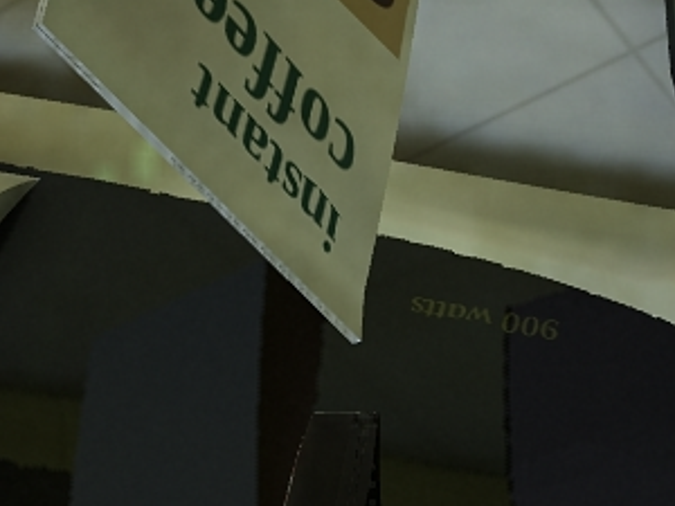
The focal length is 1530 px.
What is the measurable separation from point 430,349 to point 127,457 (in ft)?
0.274

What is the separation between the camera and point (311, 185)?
0.275 m

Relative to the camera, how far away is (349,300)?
0.276 metres

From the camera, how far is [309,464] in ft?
0.474

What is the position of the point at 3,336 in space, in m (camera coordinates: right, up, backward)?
(-0.081, -0.020, -0.381)

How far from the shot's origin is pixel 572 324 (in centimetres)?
40.8

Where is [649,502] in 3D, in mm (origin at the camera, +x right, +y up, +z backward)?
(77, -62, -375)

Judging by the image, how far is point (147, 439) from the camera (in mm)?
368

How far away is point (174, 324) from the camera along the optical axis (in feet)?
1.279

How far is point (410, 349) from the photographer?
0.395 metres

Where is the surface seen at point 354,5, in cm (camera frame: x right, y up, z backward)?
(0.3, 4.8, -30.2)

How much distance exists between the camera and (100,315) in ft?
1.274

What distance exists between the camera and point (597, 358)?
402mm

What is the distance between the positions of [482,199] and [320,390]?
0.083 metres

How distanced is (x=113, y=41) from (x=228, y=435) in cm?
15.3
